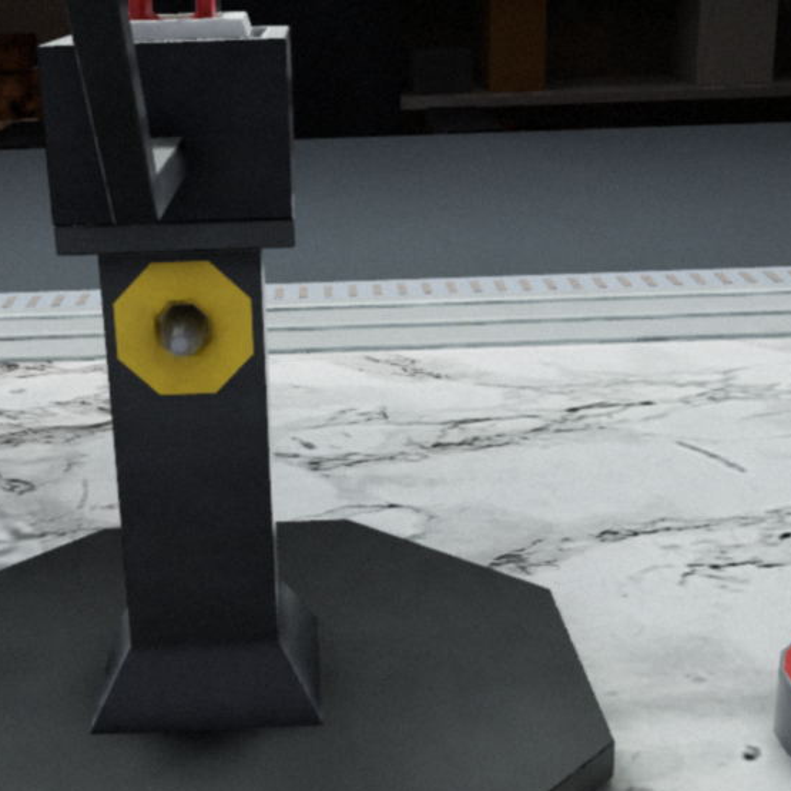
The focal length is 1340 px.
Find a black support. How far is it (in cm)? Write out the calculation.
Position in the image: (173, 146)
Opposite edges: (42, 114), (292, 105)
Span in the image = √((292 − 42)² + (114 − 105)²) = 250 px
Actual span ≈ 4.0 cm
Depth = focal length × actual span / span in the image = 1340 × 4.0 / 250 = 21.4 cm
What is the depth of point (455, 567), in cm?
31.5
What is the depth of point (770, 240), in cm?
69.7
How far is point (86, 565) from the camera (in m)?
0.323
